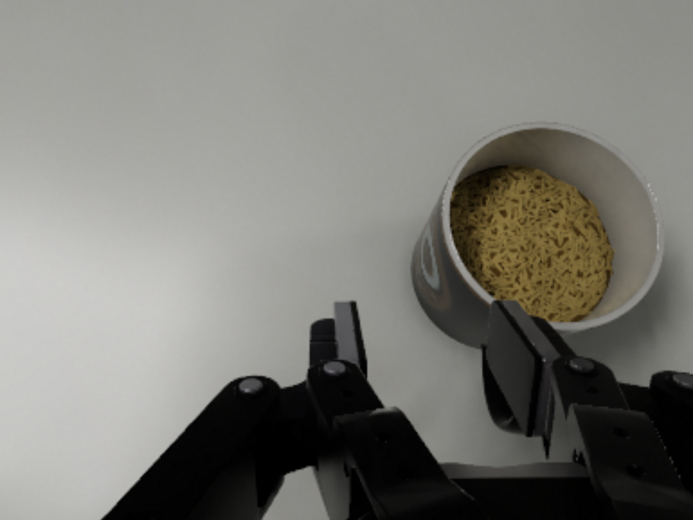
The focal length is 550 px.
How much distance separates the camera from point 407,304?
306 millimetres

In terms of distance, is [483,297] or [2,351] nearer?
[483,297]

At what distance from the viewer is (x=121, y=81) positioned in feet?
1.099

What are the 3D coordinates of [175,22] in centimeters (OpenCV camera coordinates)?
(-11.2, -15.5, 34.8)

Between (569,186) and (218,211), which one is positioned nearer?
(569,186)

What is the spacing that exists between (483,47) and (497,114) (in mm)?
48

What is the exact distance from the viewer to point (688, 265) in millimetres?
320

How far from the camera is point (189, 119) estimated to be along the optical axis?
0.330m

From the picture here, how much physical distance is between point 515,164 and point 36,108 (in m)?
0.284

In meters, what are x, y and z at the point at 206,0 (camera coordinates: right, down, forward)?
(-0.093, -0.171, 0.353)

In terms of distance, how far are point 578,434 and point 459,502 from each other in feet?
0.105

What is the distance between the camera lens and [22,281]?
0.299 metres

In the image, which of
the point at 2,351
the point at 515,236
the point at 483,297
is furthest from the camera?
the point at 2,351

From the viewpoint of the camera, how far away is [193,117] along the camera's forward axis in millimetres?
331

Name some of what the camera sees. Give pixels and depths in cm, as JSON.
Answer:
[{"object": "mug", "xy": [465, 297], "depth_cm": 23.2}]

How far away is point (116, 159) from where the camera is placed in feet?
1.054

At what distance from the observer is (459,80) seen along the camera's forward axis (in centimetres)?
34.5

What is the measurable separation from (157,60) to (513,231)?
24.2 centimetres
